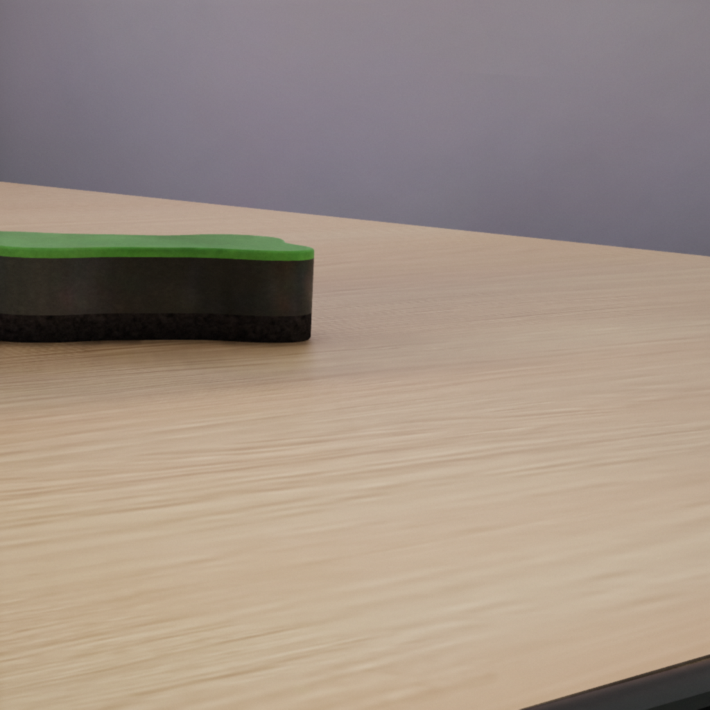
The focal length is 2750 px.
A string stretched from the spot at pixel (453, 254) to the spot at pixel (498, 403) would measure 31cm.
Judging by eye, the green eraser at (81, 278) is 55cm from the camera.
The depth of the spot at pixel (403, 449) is 43cm.
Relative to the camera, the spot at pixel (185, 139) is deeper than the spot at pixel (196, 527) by 70cm.
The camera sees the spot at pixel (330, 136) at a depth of 102cm.
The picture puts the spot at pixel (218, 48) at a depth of 105cm.
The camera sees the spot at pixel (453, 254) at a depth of 80cm.
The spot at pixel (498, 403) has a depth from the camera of 49cm.
